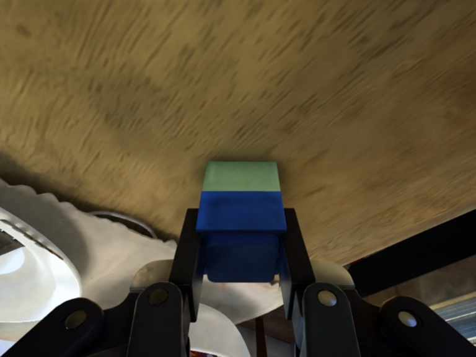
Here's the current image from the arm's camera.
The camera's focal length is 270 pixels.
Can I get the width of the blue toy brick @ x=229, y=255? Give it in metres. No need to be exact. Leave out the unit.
0.03
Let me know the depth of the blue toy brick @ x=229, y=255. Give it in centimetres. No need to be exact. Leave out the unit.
10
